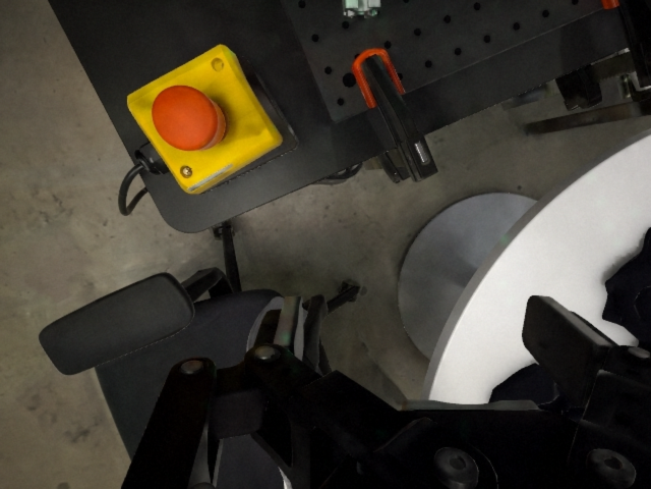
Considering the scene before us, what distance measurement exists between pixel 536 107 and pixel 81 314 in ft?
4.051

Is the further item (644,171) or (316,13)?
(644,171)

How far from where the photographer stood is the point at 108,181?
3.636ft

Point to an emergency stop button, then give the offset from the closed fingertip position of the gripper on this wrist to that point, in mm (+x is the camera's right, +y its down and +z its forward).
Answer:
[196,119], offset (-107, -96, 63)

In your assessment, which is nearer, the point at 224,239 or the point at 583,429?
the point at 583,429

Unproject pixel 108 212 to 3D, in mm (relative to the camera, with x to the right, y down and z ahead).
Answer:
(-606, -89, 1124)

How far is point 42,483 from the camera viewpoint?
49.72 inches

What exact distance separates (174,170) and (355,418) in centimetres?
24.5

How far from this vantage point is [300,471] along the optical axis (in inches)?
3.68

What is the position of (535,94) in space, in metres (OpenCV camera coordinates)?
(0.247, -0.176, 0.473)

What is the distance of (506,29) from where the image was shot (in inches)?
12.66

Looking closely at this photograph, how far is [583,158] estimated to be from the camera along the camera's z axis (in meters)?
1.209

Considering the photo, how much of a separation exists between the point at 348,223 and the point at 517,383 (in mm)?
747

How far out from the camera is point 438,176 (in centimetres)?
118.3

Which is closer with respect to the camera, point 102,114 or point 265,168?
point 265,168

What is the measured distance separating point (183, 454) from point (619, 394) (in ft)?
0.299

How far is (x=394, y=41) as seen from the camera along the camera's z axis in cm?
31.6

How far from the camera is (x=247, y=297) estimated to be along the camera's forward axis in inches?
30.82
